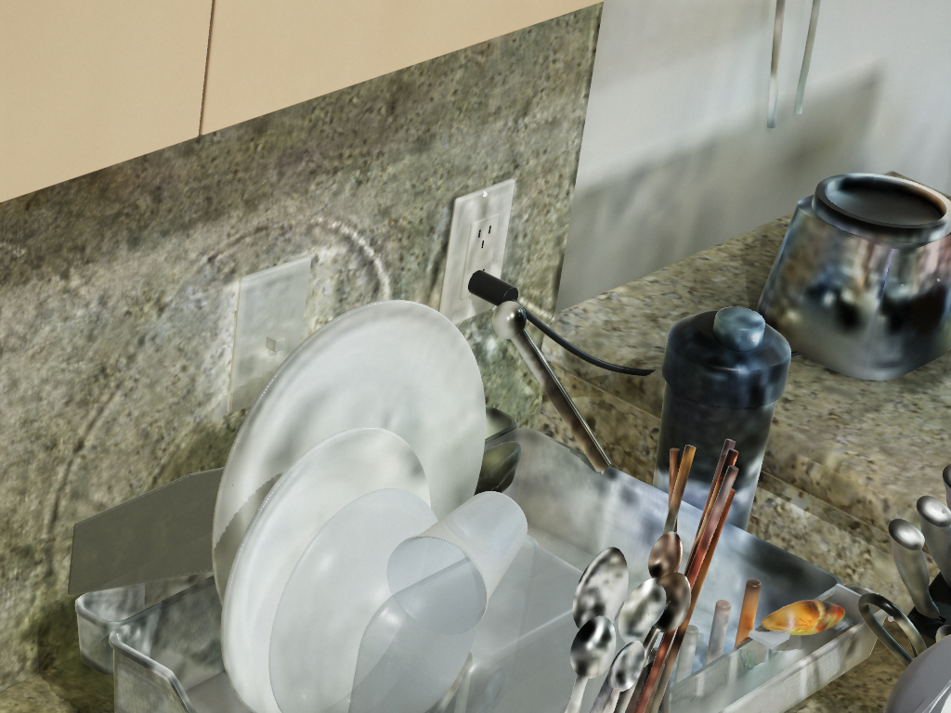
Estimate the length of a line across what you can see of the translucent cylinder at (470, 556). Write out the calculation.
True span ~ 6.0 cm
Endpoints: (424, 531), (503, 574)
Apparent span = sqrt((503 - 424)**2 + (574 - 531)**2) = 90 px
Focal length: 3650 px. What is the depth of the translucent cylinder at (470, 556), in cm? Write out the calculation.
Depth = focal length * true span / apparent span = 3650 * 6.0 / 90 = 243.3 cm
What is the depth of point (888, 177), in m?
2.993
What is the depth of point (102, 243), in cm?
246.6
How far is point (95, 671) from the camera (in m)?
2.613
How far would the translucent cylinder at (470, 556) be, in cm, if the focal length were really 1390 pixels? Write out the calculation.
Depth = focal length * true span / apparent span = 1390 * 6.0 / 90 = 92.7 cm
